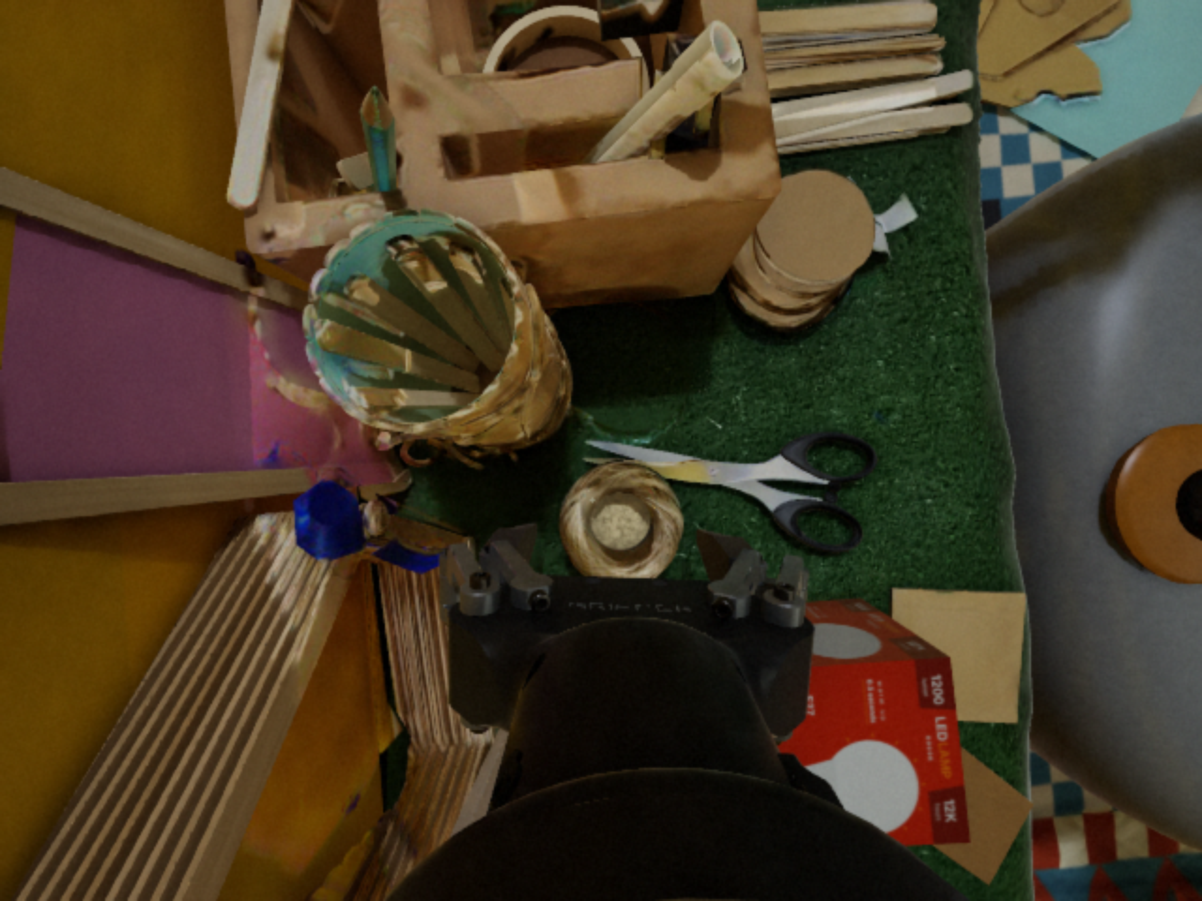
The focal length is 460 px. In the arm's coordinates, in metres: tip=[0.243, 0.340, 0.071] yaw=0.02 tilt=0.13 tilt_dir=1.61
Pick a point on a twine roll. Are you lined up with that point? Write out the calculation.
Twine roll: at (609, 498)
Spot straight below the gripper: (615, 523)
Offset right in the image ≈ -0.004 m
Offset up in the image ≈ 0.014 m
Image right, in the arm's axes = (cos(yaw), sin(yaw)) = (cos(0.02), sin(0.02)) = (1.000, 0.020)
Image up, in the arm's axes = (-sin(yaw), cos(yaw)) = (-0.020, 1.000)
Move = offset right × image right + offset up × image up = -0.004 × (1.000, 0.020) + 0.014 × (-0.020, 1.000) = (-0.004, 0.014) m
New position = tip + move = (0.243, 0.340) + (-0.004, 0.014) = (0.239, 0.354) m
Length of the move = √((-0.004)² + 0.014²) = 0.015 m
Lined up (within 0.02 m)? 0.015 < 0.02, so yes
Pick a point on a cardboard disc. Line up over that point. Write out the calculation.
Cardboard disc: at (746, 267)
Spot straight below the gripper: (615, 523)
Offset right in the image ≈ 0.065 m
Offset up in the image ≈ 0.139 m
Image right, in the arm's axes = (cos(yaw), sin(yaw)) = (cos(0.02), sin(0.02)) = (1.000, 0.020)
Image up, in the arm's axes = (-sin(yaw), cos(yaw)) = (-0.020, 1.000)
Move = offset right × image right + offset up × image up = 0.065 × (1.000, 0.020) + 0.139 × (-0.020, 1.000) = (0.062, 0.140) m
New position = tip + move = (0.243, 0.340) + (0.062, 0.140) = (0.305, 0.480) m
Length of the move = √(0.062² + 0.140²) = 0.153 m
Lined up before the move (within 0.02 m)? 0.153 ≥ 0.02, so no
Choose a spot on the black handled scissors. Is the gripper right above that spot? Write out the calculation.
Black handled scissors: at (780, 464)
Spot straight below the gripper: (615, 523)
Offset right in the image ≈ 0.091 m
Offset up in the image ≈ 0.035 m
Image right, in the arm's axes = (cos(yaw), sin(yaw)) = (cos(0.02), sin(0.02)) = (1.000, 0.020)
Image up, in the arm's axes = (-sin(yaw), cos(yaw)) = (-0.020, 1.000)
Move = offset right × image right + offset up × image up = 0.091 × (1.000, 0.020) + 0.035 × (-0.020, 1.000) = (0.090, 0.037) m
New position = tip + move = (0.243, 0.340) + (0.090, 0.037) = (0.333, 0.377) m
Length of the move = √(0.090² + 0.037²) = 0.097 m
Lined up (within 0.02 m)? 0.097 ≥ 0.02, so no
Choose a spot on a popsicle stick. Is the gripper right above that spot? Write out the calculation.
Popsicle stick: at (896, 21)
Spot straight below the gripper: (615, 523)
Offset right in the image ≈ 0.144 m
Offset up in the image ≈ 0.277 m
Image right, in the arm's axes = (cos(yaw), sin(yaw)) = (cos(0.02), sin(0.02)) = (1.000, 0.020)
Image up, in the arm's axes = (-sin(yaw), cos(yaw)) = (-0.020, 1.000)
Move = offset right × image right + offset up × image up = 0.144 × (1.000, 0.020) + 0.277 × (-0.020, 1.000) = (0.138, 0.280) m
New position = tip + move = (0.243, 0.340) + (0.138, 0.280) = (0.381, 0.620) m
Length of the move = √(0.138² + 0.280²) = 0.312 m
Lined up (within 0.02 m)? 0.312 ≥ 0.02, so no
